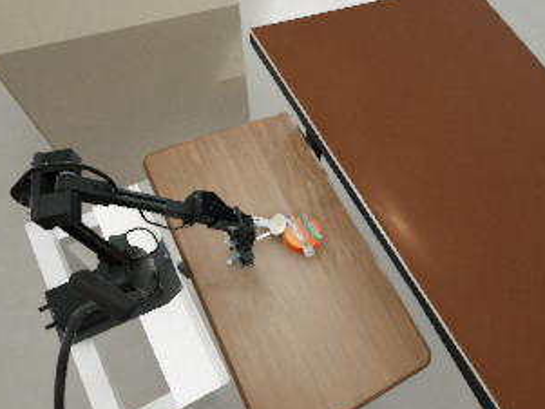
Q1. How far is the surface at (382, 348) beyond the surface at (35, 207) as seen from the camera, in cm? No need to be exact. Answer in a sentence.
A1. In this image, the surface at (382, 348) is behind the surface at (35, 207) by roughly 27 centimetres.

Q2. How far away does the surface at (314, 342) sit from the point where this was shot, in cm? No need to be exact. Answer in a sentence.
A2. The camera sees the surface at (314, 342) at a depth of 89 centimetres.

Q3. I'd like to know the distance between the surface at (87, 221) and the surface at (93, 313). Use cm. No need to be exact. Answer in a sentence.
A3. Taking depth into account, the surface at (87, 221) and the surface at (93, 313) are 29 centimetres apart.

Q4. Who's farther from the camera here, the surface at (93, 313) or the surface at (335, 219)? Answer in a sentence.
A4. Between the surface at (93, 313) and the surface at (335, 219), the one lying at greater depth is the surface at (335, 219).

